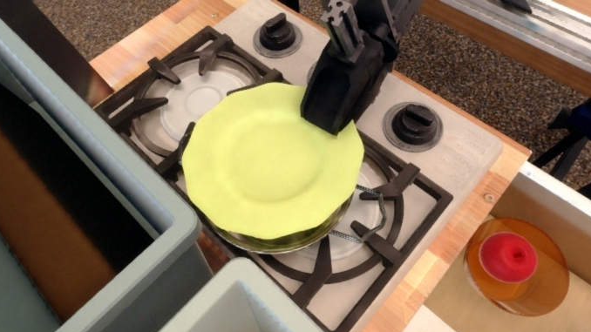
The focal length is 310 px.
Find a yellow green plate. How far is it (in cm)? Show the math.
Pixel: (315, 170)
Opposite edges: (211, 221), (309, 122)
Size in pixels = √((309 − 211)² + (221 − 122)²) = 139 px
Actual size ≈ 7.8 cm
Distance from the camera = focal length × actual size / size in pixels = 310 × 7.8 / 139 = 17.4 cm
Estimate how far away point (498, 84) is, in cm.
94.8
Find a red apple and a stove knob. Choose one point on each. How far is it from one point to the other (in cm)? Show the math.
Red apple: pixel (519, 258), depth ≈ 27.7 cm
Stove knob: pixel (421, 131), depth ≈ 24.4 cm
Offset across the image ≈ 14.5 cm
Depth offset = 27.7 − 24.4 = 3.3 cm
Distance = √(offset across the image² + depth offset²) = √(14.5² + 3.3²) = 14.9 cm
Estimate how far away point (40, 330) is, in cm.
8.4
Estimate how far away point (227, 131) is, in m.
0.18
